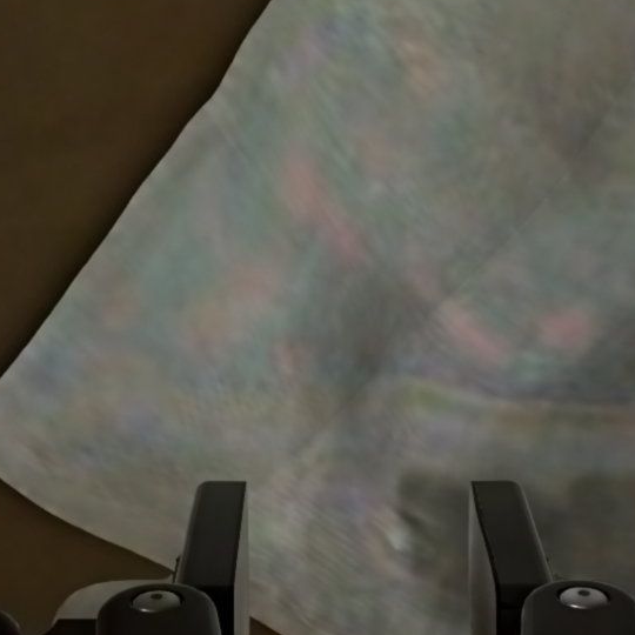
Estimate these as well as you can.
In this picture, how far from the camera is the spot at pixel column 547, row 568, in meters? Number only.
0.156
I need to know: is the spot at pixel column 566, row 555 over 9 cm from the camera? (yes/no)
Yes
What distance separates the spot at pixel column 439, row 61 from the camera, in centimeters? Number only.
18.6
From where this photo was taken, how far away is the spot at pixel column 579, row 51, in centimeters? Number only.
18.3
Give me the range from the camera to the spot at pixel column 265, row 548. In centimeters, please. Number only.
22.2
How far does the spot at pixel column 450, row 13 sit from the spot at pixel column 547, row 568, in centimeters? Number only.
7.5
